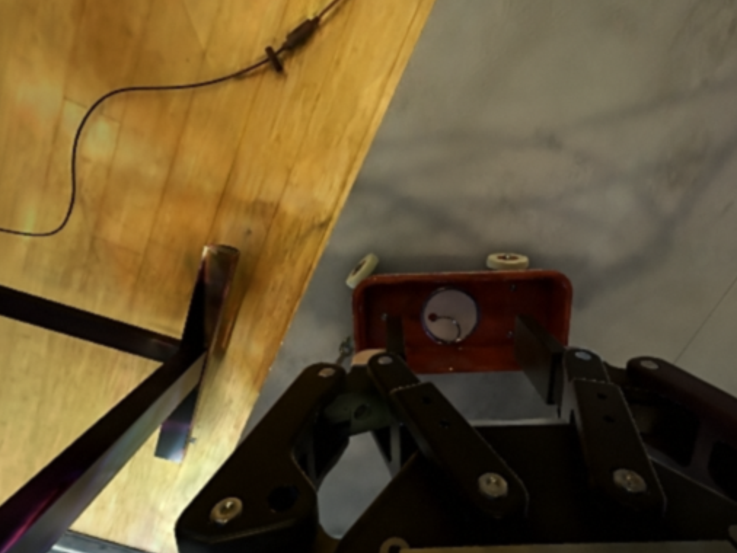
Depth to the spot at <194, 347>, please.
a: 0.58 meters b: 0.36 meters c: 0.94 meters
c

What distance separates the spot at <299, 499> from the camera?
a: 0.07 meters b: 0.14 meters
a

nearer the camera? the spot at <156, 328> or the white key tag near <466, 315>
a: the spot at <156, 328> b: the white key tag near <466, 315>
b

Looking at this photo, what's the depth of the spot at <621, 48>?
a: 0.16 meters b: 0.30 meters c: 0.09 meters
a

